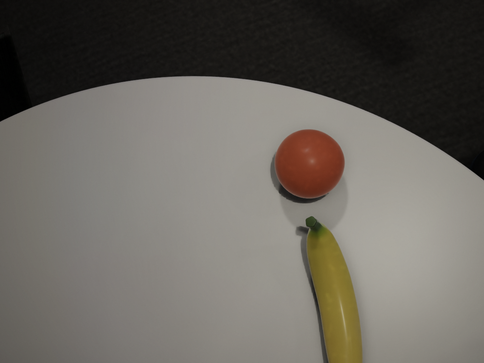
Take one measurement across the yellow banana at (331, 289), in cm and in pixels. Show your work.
Physical span ≈ 3.8 cm
Opposite edges: (315, 293), (353, 286)
Apparent span = √((353 - 315)² + (293 - 286)²) = 39 px
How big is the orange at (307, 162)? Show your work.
Physical span ≈ 7.1 cm
Opposite edges: (277, 148), (340, 179)
Apparent span = √((340 - 277)² + (179 - 148)²) = 70 px
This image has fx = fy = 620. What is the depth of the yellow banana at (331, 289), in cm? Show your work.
Depth = focal length × physical span / apparent span = 620 × 3.8 / 39 = 60.4 cm
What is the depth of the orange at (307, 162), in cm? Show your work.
Depth = focal length × physical span / apparent span = 620 × 7.1 / 70 = 62.9 cm
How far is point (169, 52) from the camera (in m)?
1.524
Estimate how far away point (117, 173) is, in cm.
70.9
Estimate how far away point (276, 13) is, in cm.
150.6
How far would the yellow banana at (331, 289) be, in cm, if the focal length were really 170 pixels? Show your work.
Depth = focal length × physical span / apparent span = 170 × 3.8 / 39 = 16.6 cm
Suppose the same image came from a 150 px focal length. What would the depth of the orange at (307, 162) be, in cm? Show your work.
Depth = focal length × physical span / apparent span = 150 × 7.1 / 70 = 15.2 cm
